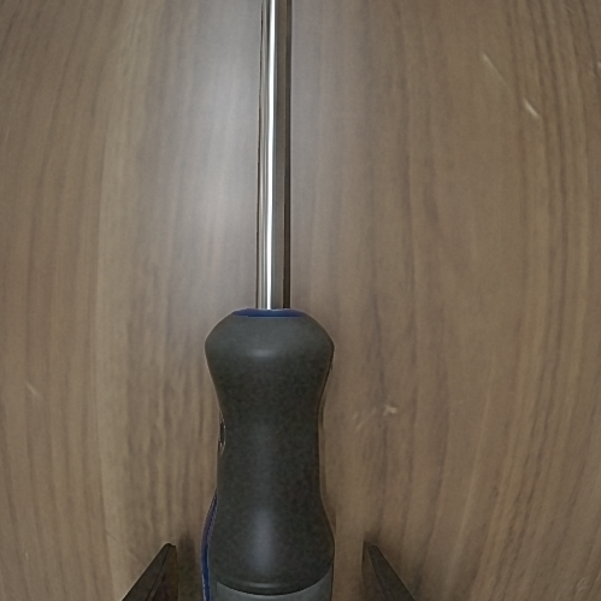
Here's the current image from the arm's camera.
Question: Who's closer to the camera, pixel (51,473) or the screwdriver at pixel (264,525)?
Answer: the screwdriver at pixel (264,525)

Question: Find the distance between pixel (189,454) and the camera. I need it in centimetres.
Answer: 11.7 centimetres

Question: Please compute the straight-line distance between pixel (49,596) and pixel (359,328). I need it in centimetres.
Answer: 14.0 centimetres

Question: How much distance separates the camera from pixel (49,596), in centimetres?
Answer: 12.0 centimetres

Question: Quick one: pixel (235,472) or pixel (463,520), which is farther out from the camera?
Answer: pixel (463,520)

